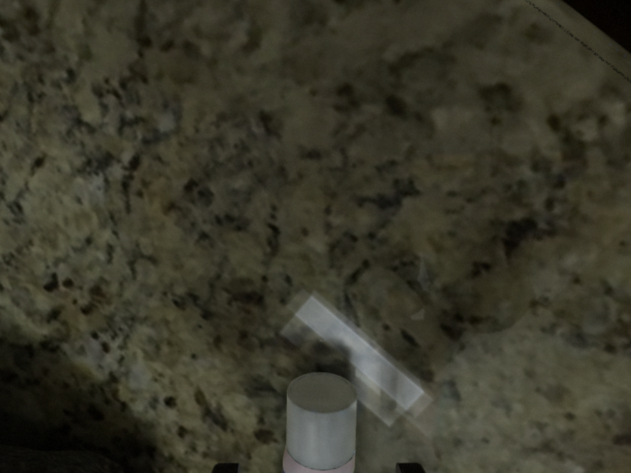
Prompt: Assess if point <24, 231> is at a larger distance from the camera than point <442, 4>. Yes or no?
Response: yes

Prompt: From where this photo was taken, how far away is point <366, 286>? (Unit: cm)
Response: 12.7

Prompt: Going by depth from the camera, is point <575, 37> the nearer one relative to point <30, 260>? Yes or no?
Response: yes

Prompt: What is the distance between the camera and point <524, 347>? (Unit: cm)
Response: 12.4

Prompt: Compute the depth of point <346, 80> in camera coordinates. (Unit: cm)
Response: 12.0

